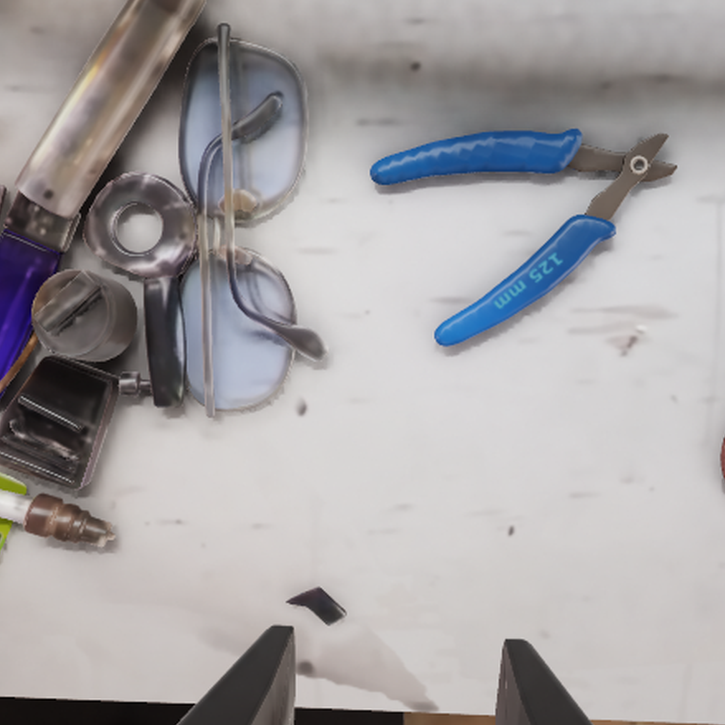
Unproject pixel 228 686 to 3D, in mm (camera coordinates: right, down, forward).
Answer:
(-14, 33, 90)

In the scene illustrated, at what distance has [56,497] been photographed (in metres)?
0.358

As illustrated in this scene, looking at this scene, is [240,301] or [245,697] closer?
[245,697]

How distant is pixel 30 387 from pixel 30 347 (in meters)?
0.016

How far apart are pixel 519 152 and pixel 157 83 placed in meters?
0.137

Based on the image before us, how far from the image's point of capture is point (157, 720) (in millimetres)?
1103

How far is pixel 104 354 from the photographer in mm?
340

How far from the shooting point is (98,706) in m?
1.105

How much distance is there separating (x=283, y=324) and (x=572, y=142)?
128 millimetres

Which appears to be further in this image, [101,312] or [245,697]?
[101,312]

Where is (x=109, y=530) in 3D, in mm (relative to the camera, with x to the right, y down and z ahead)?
(-102, 68, 359)

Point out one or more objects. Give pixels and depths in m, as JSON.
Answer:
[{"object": "blue handled side cutters", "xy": [441, 161], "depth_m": 0.325}, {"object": "short grey cylinder", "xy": [98, 324], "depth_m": 0.332}, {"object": "glasses", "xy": [248, 104], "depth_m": 0.331}, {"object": "black plastic block", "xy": [53, 415], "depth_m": 0.345}]

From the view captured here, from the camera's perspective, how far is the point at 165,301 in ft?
1.116

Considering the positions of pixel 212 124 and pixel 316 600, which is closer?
pixel 212 124

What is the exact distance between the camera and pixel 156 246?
33.9 cm

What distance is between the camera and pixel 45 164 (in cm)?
32.1

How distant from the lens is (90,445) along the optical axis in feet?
1.145

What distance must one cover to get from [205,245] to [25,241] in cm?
7.0
